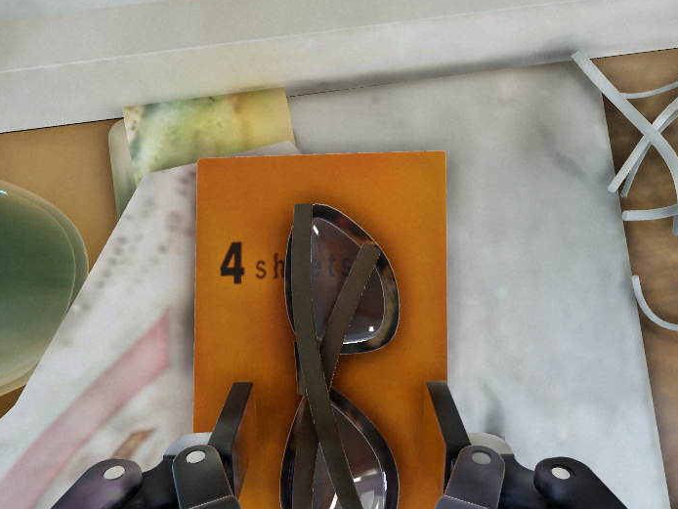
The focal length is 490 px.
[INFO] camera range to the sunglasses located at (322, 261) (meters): 0.18
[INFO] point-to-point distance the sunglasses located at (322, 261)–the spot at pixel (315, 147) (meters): 0.06
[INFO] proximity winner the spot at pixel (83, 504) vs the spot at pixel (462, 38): spot at pixel (83, 504)
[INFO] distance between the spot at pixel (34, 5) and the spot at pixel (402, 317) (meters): 0.17
